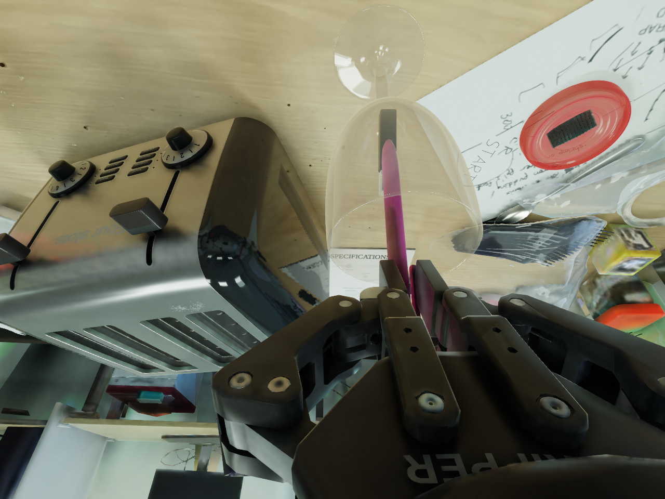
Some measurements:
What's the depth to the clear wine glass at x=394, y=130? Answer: ~166 millimetres
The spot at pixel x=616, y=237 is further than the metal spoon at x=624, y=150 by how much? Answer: ~89 millimetres
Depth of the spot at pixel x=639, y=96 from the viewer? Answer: ~319 millimetres
